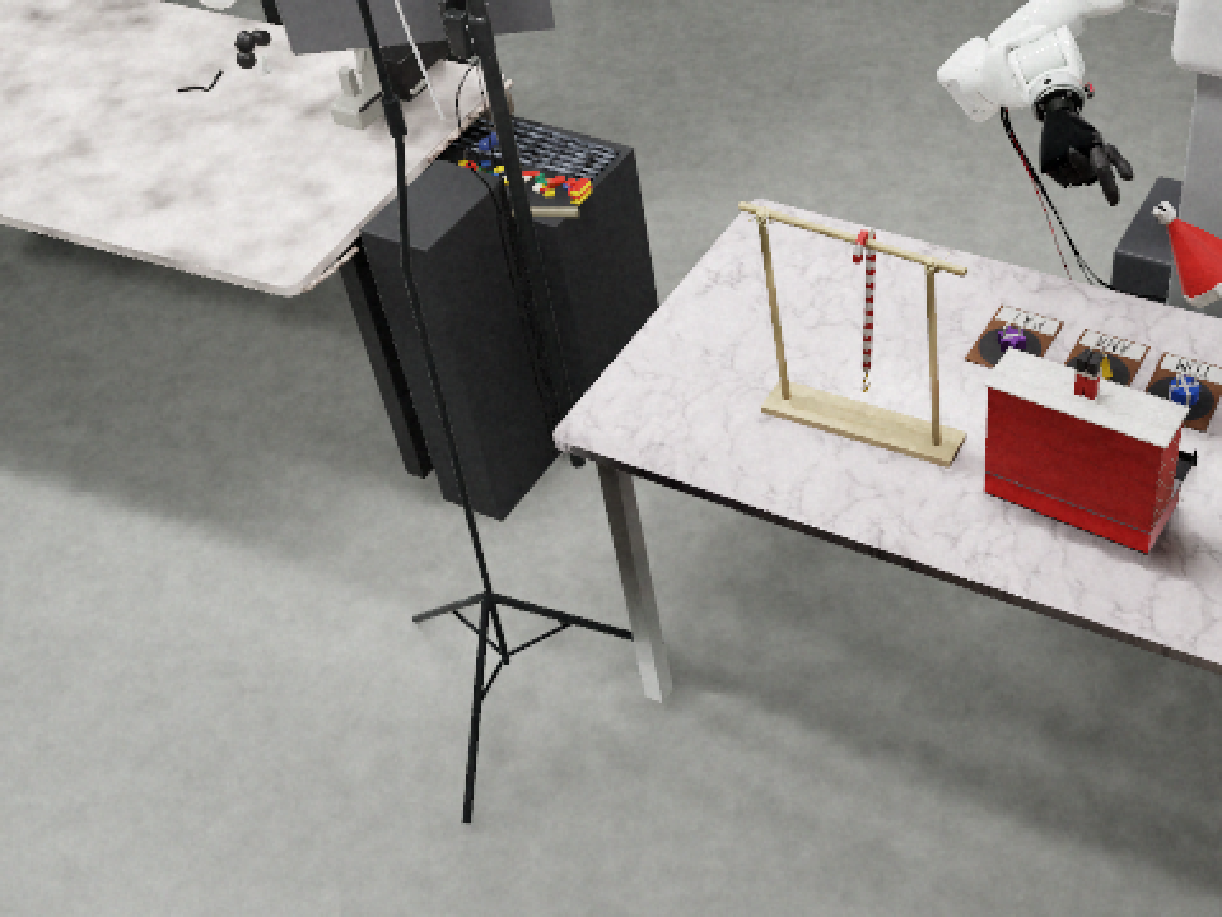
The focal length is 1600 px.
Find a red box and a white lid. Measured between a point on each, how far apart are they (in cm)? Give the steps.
Red box: at (1080, 472), depth ≈ 231.4 cm
White lid: at (1088, 396), depth ≈ 225.4 cm
Offset in the image plane ≈ 10.8 cm
Depth offset = 231.4 − 225.4 = 6.0 cm
Straight-line distance = √(offset in the image plane² + depth offset²) = √(10.8² + 6.0²) = 12.4 cm
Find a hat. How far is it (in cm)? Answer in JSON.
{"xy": [1207, 263], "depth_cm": 227.1}
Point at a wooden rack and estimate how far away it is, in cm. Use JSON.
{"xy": [833, 416], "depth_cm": 257.3}
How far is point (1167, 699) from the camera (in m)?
3.07
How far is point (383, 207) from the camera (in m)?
3.09
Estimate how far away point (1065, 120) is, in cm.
229.7
